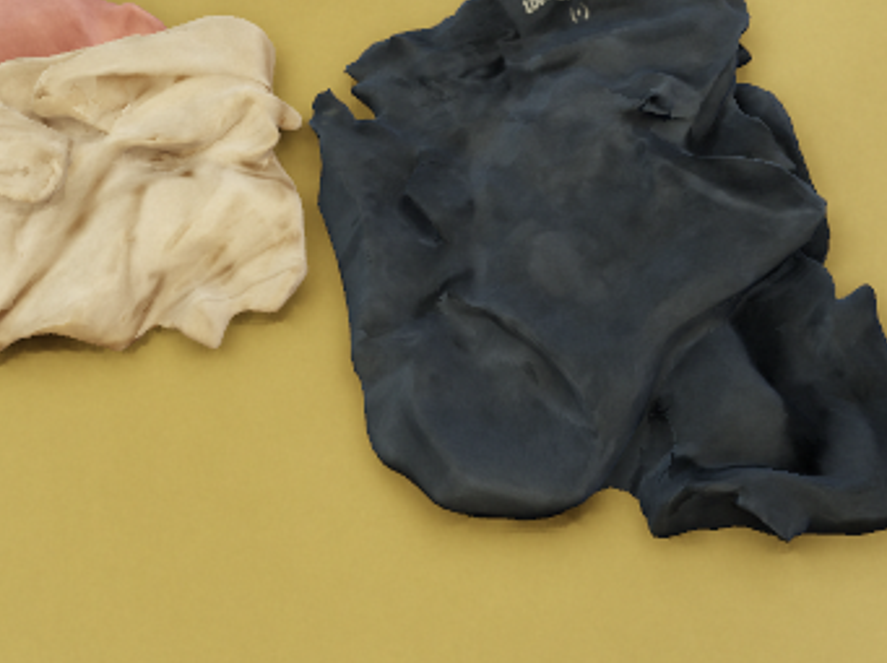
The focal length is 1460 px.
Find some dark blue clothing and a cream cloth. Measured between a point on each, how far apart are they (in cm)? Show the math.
Dark blue clothing: pixel (573, 334), depth ≈ 59.6 cm
Cream cloth: pixel (107, 152), depth ≈ 64.4 cm
Difference across the image ≈ 21.8 cm
Depth difference = 64.4 - 59.6 = 4.8 cm
Total distance = sqrt(difference across the image^2 + depth difference^2) = sqrt(21.8^2 + 4.8^2) = 22.3 cm
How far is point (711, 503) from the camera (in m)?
0.564
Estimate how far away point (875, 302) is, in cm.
61.9
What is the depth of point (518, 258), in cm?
61.5
